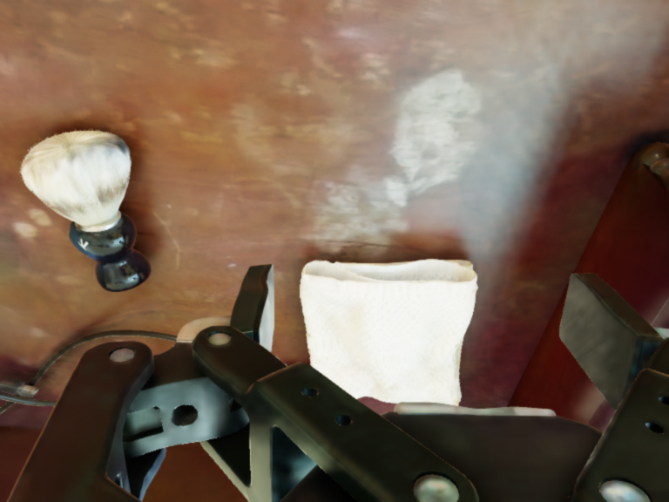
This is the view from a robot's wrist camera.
### how far away is the black handled shaving brush @ (x=66, y=176) from the camera in this shot
Report lengths in millimeters.
299

### how far away is the white towel @ (x=409, y=343) from the camera in this shot
Report lengths in millimeters.
384

### how far away is the point at (x=566, y=24) from the camera in this shot
Report lengths in millimeters.
290

### how far away is the black cable @ (x=24, y=390) from the camera in this shot
Report lengths in millimeters.
454

### how far away is the point at (x=406, y=435) from the camera in this shot
Report lengths in millimeters.
83

